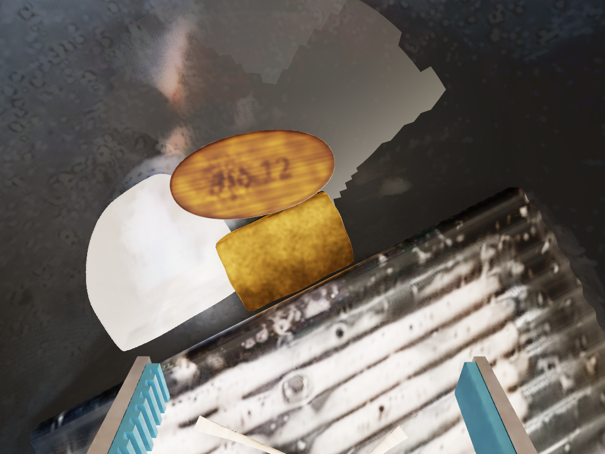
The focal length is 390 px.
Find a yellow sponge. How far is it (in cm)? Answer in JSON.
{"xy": [285, 269], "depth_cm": 34.4}
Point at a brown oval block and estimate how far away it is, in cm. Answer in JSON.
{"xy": [226, 174], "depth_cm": 30.9}
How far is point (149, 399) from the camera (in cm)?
11.2
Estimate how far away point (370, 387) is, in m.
0.276
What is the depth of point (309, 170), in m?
0.322
